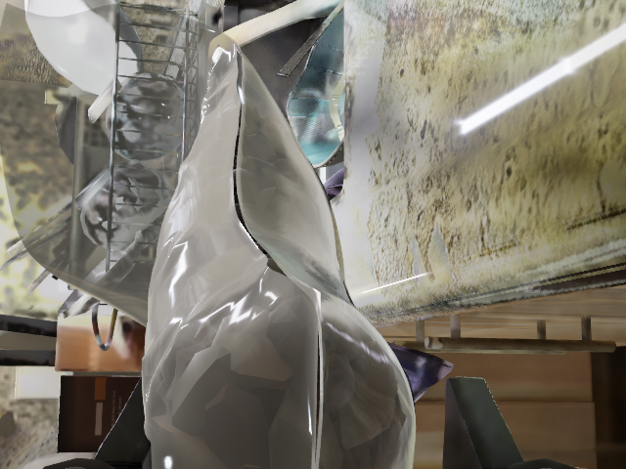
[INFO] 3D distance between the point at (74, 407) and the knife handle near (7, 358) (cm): 16.1
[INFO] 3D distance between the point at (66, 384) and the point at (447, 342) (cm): 88.9
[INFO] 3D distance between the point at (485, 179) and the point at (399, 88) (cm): 12.9
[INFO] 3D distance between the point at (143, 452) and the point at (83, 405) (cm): 144.9
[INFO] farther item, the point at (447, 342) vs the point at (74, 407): point at (74, 407)
